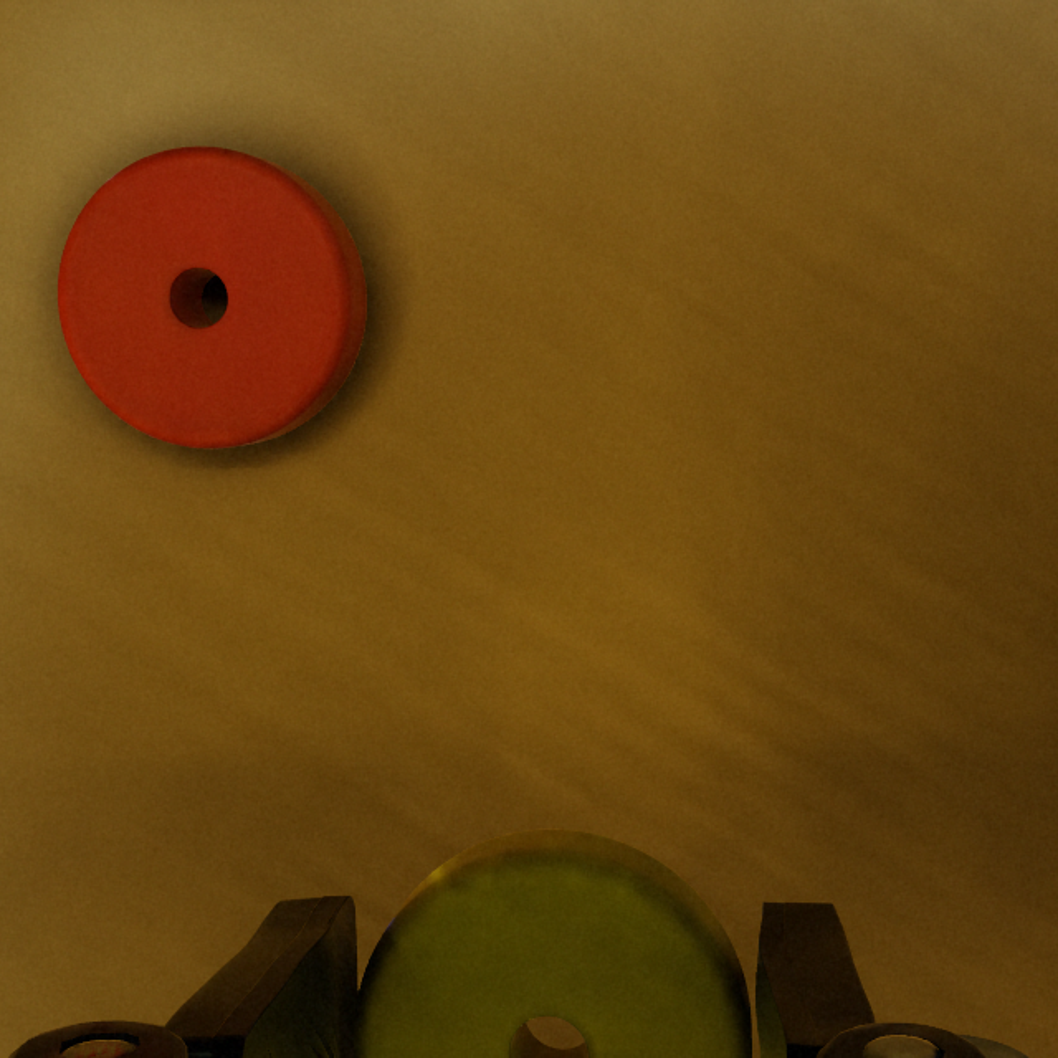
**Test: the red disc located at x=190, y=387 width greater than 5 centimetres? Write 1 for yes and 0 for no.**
0

